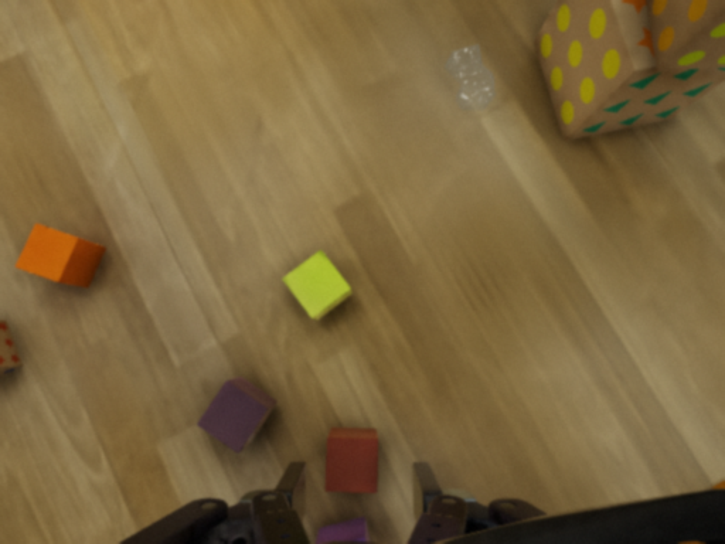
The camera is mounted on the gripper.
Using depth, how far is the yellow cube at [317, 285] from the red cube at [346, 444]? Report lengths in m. Roughly 0.080 meters.
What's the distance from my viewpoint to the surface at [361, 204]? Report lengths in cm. Roughly 25.3 centimeters.
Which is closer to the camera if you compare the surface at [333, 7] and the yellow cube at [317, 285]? The yellow cube at [317, 285].
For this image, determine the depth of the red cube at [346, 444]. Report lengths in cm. Roughly 20.7 centimeters.
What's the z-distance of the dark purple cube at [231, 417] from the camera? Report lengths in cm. Roughly 21.0 centimeters.
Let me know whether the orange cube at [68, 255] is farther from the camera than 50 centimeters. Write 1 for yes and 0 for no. 0
